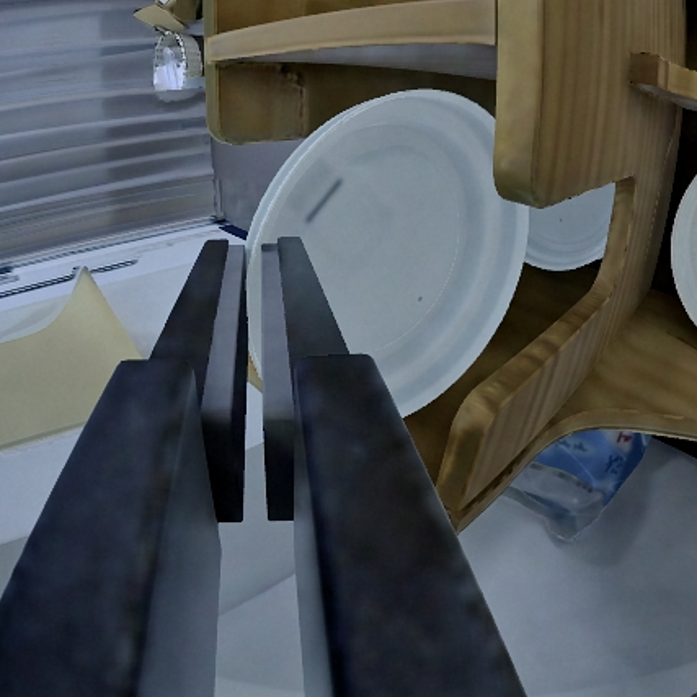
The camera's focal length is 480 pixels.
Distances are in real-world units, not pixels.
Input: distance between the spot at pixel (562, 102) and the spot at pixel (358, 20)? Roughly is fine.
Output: 4 centimetres
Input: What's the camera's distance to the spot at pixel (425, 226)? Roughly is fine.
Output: 12 centimetres
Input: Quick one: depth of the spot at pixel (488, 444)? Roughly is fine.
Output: 10 centimetres
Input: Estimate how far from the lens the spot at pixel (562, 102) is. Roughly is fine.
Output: 7 centimetres
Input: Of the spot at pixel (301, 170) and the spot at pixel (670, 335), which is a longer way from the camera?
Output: the spot at pixel (670, 335)
